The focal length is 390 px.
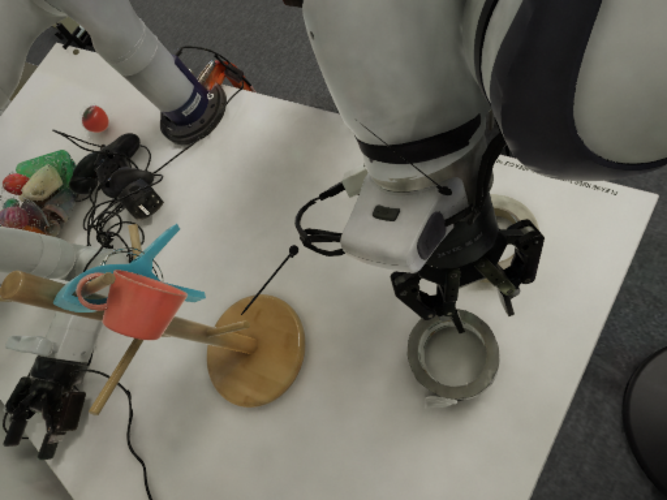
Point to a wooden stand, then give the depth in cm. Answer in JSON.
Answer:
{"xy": [252, 349], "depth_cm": 56.5}

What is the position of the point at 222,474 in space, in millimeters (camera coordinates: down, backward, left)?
(310, -542, 154)

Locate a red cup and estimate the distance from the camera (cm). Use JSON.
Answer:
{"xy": [147, 314], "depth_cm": 29.4}

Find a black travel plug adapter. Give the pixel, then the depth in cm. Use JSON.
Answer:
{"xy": [142, 205], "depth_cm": 74.4}

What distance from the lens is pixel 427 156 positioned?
0.24 m

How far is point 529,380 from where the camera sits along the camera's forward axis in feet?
1.49

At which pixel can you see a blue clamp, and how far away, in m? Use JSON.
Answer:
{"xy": [141, 263], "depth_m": 0.348}

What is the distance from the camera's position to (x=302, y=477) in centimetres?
50.4

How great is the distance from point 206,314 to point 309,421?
24.7 centimetres

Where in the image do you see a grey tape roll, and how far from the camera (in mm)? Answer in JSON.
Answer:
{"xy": [418, 340], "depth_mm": 465}

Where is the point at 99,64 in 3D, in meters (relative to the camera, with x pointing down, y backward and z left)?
(-0.503, -1.064, 0.633)

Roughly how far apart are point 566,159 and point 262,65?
206.4 cm

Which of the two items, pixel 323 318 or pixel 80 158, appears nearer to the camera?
pixel 323 318

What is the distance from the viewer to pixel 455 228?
11.45 inches

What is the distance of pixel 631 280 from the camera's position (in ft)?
3.56

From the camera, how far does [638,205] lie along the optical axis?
0.48m

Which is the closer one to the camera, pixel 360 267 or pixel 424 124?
pixel 424 124

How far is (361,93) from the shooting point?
0.22 m

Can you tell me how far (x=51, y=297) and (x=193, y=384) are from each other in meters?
0.35

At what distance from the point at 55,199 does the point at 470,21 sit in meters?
0.92

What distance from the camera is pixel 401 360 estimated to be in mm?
511

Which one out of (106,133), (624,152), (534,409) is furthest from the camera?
(106,133)
